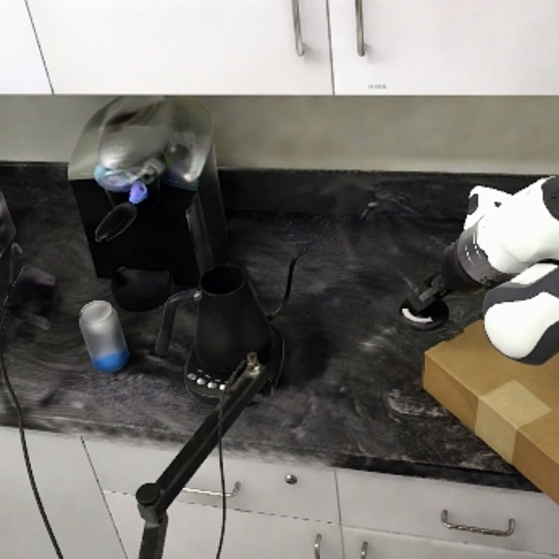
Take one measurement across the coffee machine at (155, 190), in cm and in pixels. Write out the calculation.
True size ≈ 27.1 cm
Endpoints: (76, 202), (219, 182)
Size in pixels = √((219 - 76)² + (202 - 182)²) = 144 px
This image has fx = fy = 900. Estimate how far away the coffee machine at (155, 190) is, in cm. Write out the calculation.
Depth = focal length × true size / size in pixels = 900 × 27.1 / 144 = 169.4 cm
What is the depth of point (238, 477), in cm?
152.4
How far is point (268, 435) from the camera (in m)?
1.438
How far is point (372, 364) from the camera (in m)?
1.519
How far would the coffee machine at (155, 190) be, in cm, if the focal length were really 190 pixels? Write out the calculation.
Depth = focal length × true size / size in pixels = 190 × 27.1 / 144 = 35.8 cm
